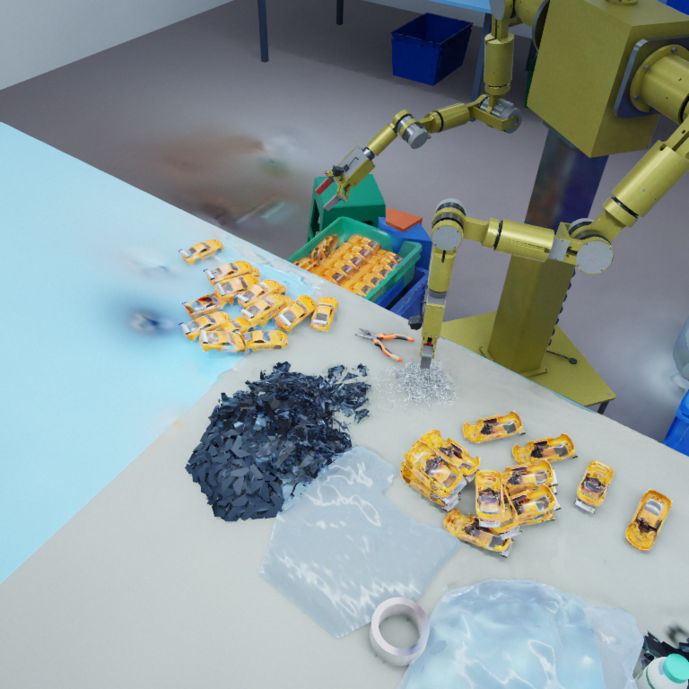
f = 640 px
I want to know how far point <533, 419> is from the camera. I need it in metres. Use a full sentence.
Seen from the camera, point <533, 419> lies at a depth of 1.50 m.
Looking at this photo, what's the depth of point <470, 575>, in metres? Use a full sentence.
Seen from the camera, point <470, 575> lies at a depth of 1.22 m.
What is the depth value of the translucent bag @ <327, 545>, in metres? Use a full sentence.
The translucent bag @ <327, 545> appears at a camera distance of 1.23 m.
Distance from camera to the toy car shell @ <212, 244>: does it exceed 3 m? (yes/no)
no
